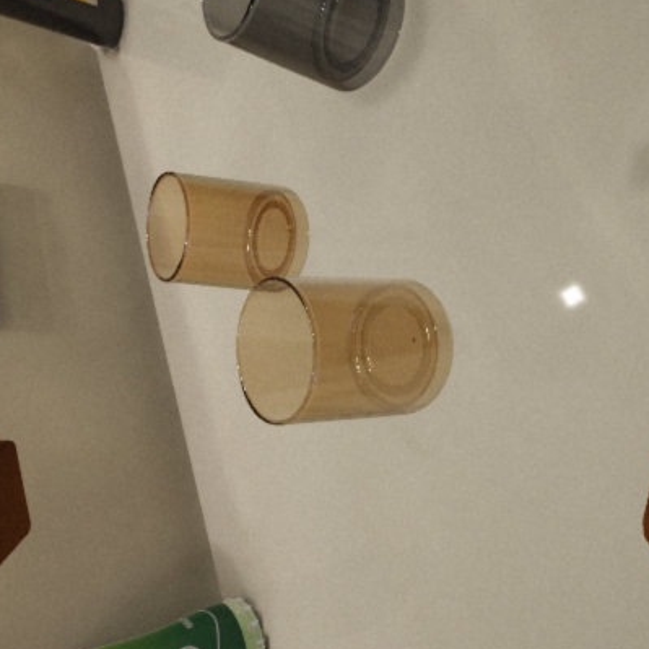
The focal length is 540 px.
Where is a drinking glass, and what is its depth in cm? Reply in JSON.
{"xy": [368, 368], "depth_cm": 24.6}
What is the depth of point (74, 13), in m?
0.627
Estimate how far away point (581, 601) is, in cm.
23.5
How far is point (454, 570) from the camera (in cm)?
29.0
